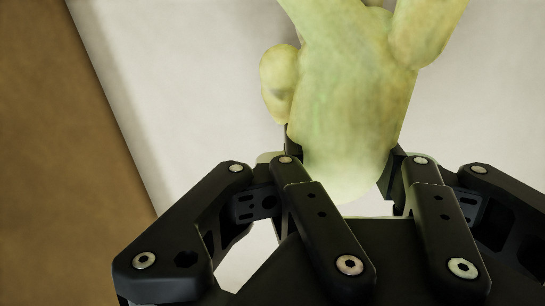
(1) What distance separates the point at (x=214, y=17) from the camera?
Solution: 0.192m
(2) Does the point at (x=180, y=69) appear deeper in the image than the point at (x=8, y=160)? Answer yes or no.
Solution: Yes
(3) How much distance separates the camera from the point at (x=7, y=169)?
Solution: 0.136m
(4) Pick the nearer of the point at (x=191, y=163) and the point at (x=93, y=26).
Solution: The point at (x=93, y=26)
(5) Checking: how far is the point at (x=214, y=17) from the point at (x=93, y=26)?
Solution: 0.070m
